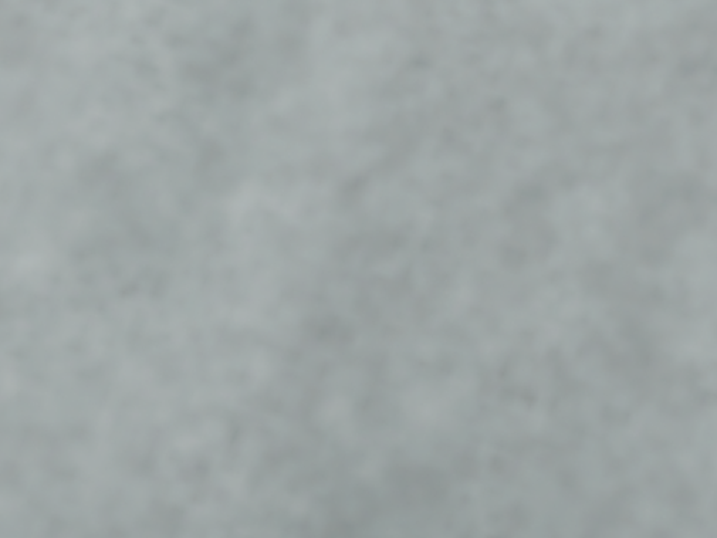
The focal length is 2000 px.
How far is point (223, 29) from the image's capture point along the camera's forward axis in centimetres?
19.3

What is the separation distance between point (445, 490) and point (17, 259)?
0.046 m

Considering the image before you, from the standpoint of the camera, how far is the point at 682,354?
0.185m

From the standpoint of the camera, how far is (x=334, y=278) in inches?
7.46

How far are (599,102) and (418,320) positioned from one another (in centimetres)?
2.7

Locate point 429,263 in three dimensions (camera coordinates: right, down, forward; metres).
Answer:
(0.007, -0.001, 0.189)

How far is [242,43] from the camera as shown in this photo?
19.3cm

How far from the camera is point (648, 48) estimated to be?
18.9 centimetres

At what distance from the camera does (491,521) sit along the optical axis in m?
0.185

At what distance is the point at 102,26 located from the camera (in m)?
0.193

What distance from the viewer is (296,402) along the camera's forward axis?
0.616ft

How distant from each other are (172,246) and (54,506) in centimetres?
2.6

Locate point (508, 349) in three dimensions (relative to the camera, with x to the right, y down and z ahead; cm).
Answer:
(1.4, 0.8, 18.7)

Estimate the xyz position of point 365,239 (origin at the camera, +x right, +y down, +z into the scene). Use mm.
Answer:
(1, -3, 190)

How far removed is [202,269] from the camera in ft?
0.628
